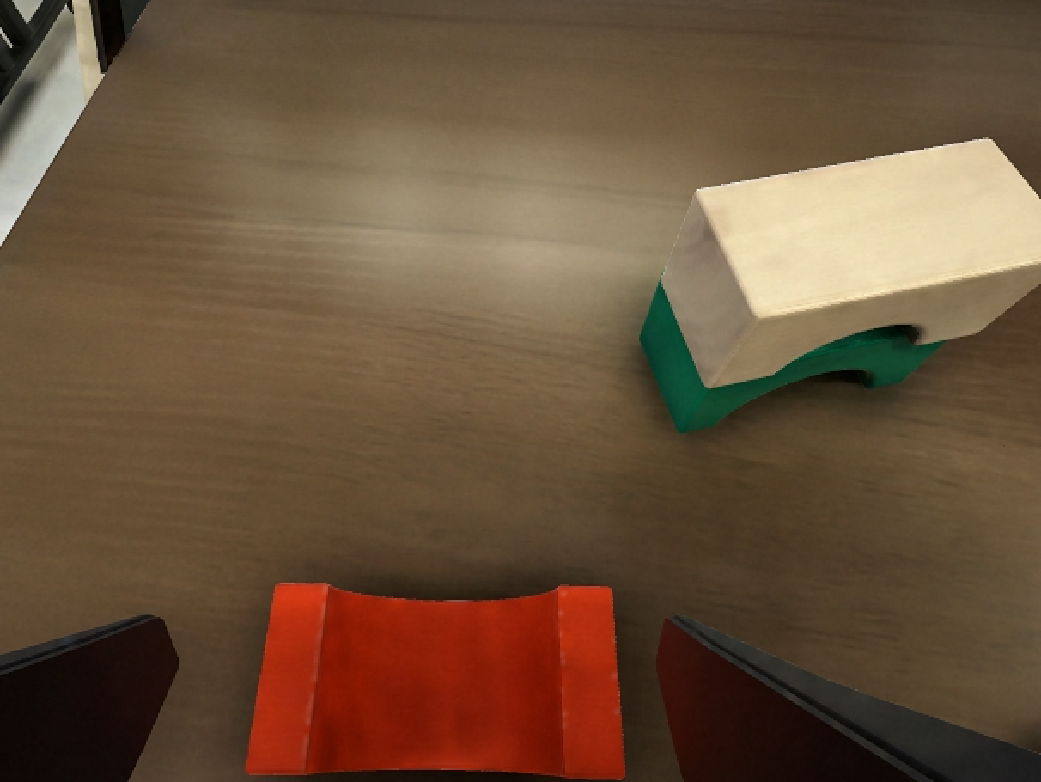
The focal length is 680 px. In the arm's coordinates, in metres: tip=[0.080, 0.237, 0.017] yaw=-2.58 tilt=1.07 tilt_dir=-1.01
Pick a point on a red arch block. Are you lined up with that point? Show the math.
Red arch block: at (526, 693)
Where the gripper would land if lowered vertically: (431, 660)
Gap right in the image ≈ 0.018 m
Gap up in the image ≈ -0.007 m
Image right, in the arm's axes = (cos(yaw), sin(yaw)) = (cos(-2.58), sin(-2.58)) = (-0.846, -0.533)
Image up, in the arm's axes = (-sin(yaw), cos(yaw)) = (0.533, -0.846)
Move = gap right × image right + gap up × image up = 0.018 × (-0.846, -0.533) + (-0.007) × (0.533, -0.846) = (-0.019, -0.004) m
Target = tip + move = (0.080, 0.237) + (-0.019, -0.004) = (0.061, 0.233) m
Length of the move = √((-0.019)² + (-0.004)²) = 0.019 m
Lined up (within 0.02 m)? 0.019 < 0.02, so yes
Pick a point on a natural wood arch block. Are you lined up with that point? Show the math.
Natural wood arch block: at (870, 263)
Where the gripper would land if lowered vertically: (431, 660)
Gap right in the image ≈ 0.076 m
Gap up in the image ≈ 0.057 m
Image right, in the arm's axes = (cos(yaw), sin(yaw)) = (cos(-2.58), sin(-2.58)) = (-0.846, -0.533)
Image up, in the arm's axes = (-sin(yaw), cos(yaw)) = (0.533, -0.846)
Move = gap right × image right + gap up × image up = 0.076 × (-0.846, -0.533) + 0.057 × (0.533, -0.846) = (-0.034, -0.089) m
Target = tip + move = (0.080, 0.237) + (-0.034, -0.089) = (0.046, 0.148) m
Length of the move = √((-0.034)² + (-0.089)²) = 0.095 m
Lined up (within 0.02 m)? 0.095 ≥ 0.02, so no
